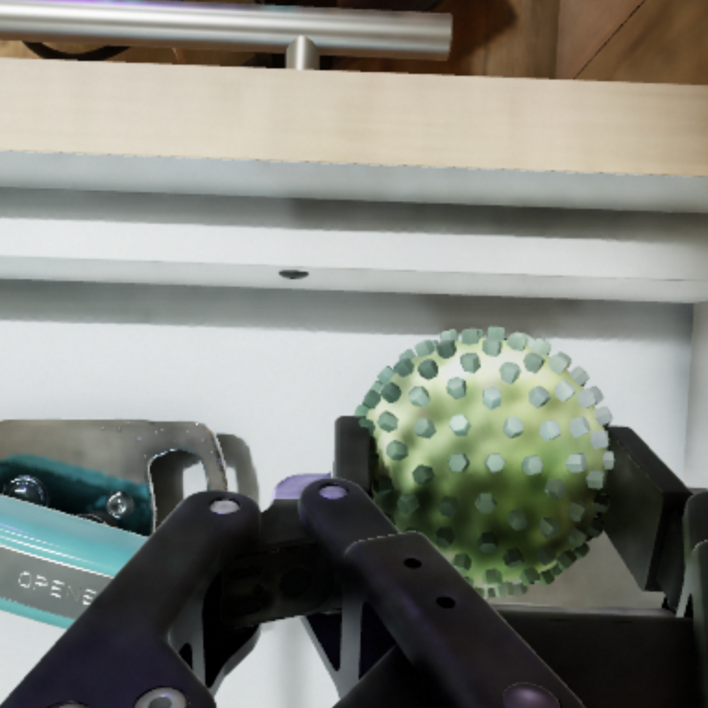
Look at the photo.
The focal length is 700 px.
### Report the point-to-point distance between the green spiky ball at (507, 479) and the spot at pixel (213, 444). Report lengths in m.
Approximately 0.089 metres.

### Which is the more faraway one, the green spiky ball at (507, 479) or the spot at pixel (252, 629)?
Farther: the green spiky ball at (507, 479)

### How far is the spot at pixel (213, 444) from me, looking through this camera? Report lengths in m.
That's 0.198 metres.

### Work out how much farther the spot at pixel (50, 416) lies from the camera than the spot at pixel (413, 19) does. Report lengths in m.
Approximately 0.039 metres.

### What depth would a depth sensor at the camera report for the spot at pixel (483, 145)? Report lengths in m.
About 0.140 metres.

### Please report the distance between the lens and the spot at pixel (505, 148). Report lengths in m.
Roughly 0.140 metres from the viewpoint.

